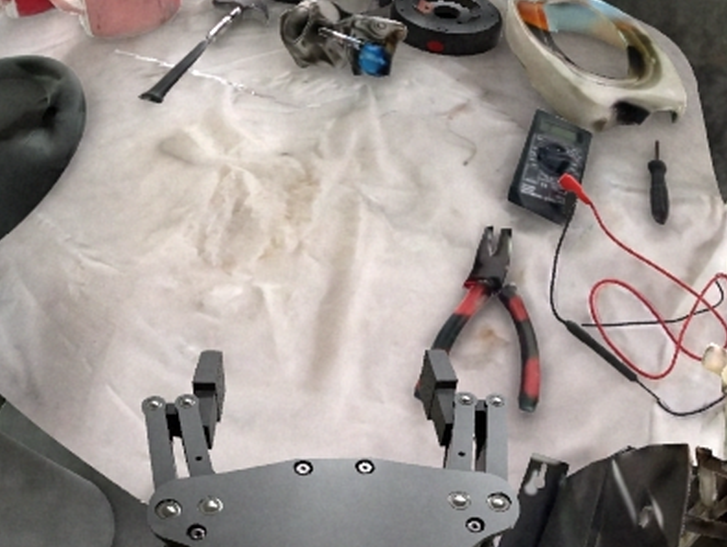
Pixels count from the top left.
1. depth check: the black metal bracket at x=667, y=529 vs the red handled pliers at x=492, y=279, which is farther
the red handled pliers
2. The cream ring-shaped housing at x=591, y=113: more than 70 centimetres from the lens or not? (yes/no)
no
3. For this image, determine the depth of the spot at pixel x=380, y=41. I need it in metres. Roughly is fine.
0.57 metres
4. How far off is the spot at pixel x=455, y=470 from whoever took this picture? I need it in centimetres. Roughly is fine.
13 centimetres
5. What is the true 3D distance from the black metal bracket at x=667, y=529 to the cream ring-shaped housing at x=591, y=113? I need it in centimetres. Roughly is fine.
47 centimetres
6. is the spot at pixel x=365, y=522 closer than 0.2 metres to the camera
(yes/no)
yes
